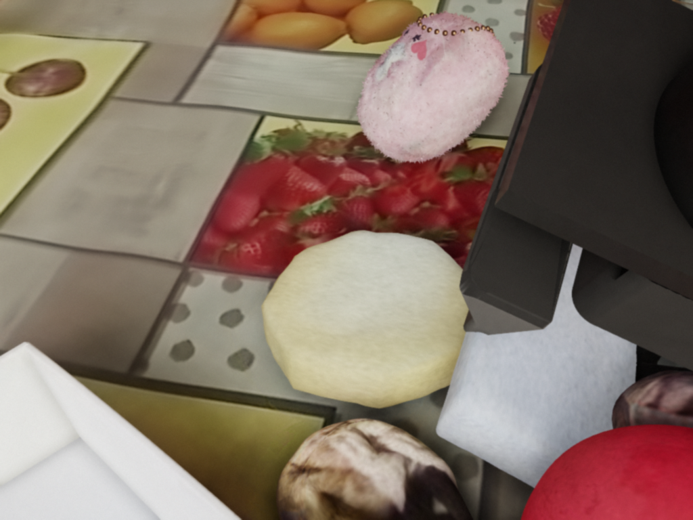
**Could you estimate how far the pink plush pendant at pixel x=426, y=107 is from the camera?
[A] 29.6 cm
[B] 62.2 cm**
[A] 29.6 cm

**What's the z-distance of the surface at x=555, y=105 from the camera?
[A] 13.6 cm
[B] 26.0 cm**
[A] 13.6 cm

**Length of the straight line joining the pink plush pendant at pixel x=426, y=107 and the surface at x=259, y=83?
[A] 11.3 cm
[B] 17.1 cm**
[A] 11.3 cm

